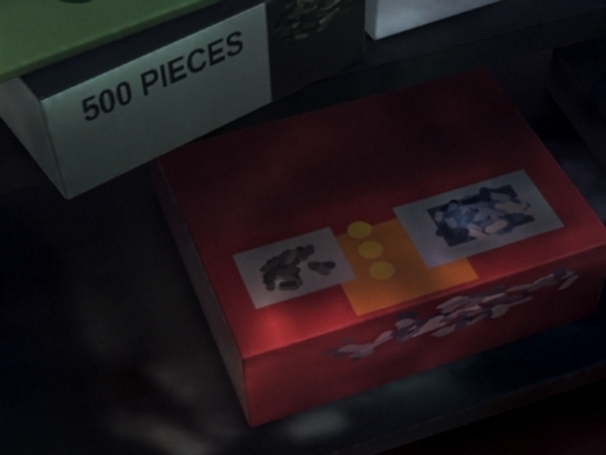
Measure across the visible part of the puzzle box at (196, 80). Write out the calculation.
True span ≈ 16.5 cm
Edges: (23, 145), (365, 18)
Apparent span = √((365 - 23)² + (145 - 18)²) = 365 px
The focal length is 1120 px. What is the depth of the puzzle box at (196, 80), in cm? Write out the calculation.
Distance from the camera = focal length × true span / apparent span = 1120 × 16.5 / 365 = 50.6 cm
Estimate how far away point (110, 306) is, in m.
0.70
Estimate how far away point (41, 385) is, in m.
0.66
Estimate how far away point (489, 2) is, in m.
0.56
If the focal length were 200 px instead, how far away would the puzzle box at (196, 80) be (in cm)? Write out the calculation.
Distance from the camera = focal length × true span / apparent span = 200 × 16.5 / 365 = 9.0 cm
